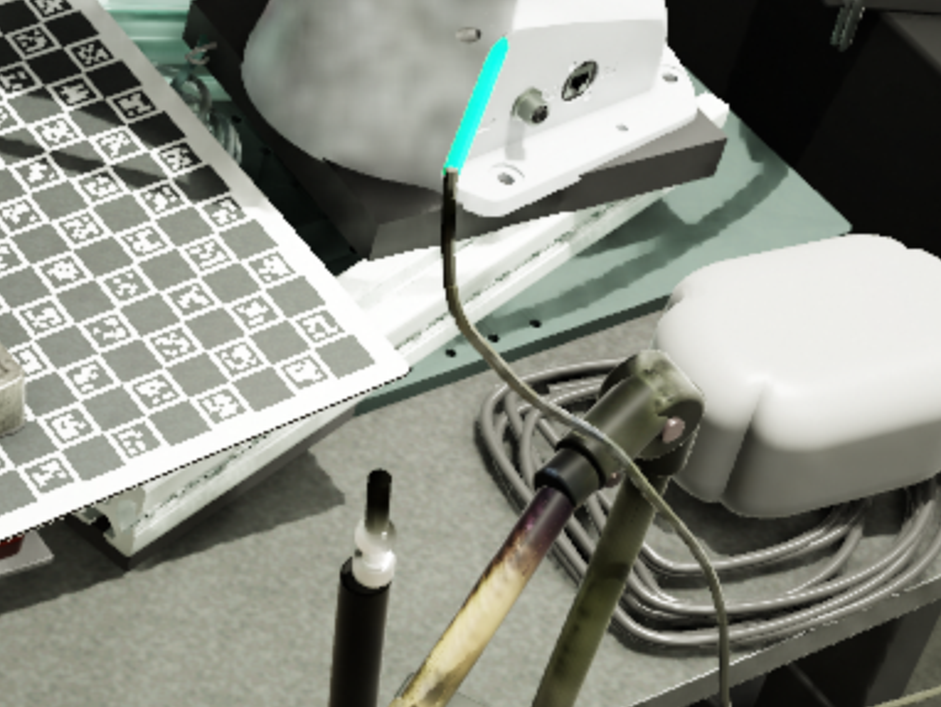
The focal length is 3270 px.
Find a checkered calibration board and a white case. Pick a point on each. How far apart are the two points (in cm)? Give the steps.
Checkered calibration board: pixel (151, 328), depth ≈ 137.6 cm
White case: pixel (865, 397), depth ≈ 141.2 cm
Offset in the image plane ≈ 30.7 cm
Depth offset = 141.2 - 137.6 = 3.6 cm
Distance = √(offset in the image plane² + depth offset²) = √(30.7² + 3.6²) = 30.9 cm
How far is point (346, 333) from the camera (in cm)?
138.3
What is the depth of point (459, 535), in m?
1.415
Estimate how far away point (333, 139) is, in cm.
147.6
